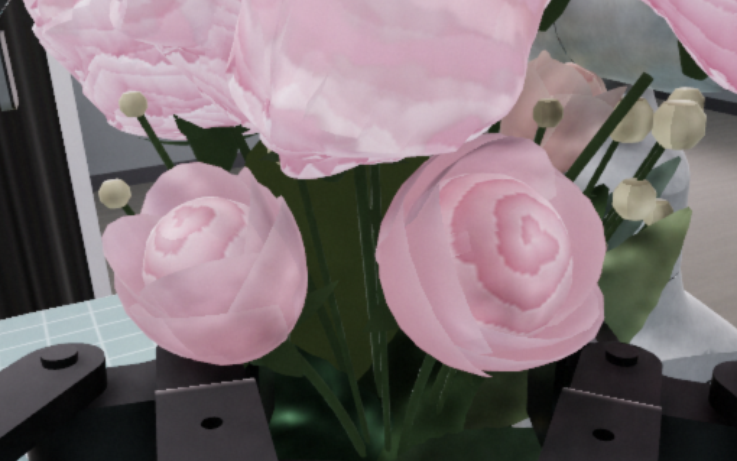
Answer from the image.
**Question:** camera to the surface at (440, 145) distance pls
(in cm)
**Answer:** ~6.7 cm

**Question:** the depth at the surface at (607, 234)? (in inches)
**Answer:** ~5.7 in

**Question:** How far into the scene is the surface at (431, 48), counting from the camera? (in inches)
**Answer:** ~2.5 in

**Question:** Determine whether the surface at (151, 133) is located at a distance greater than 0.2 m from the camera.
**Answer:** no

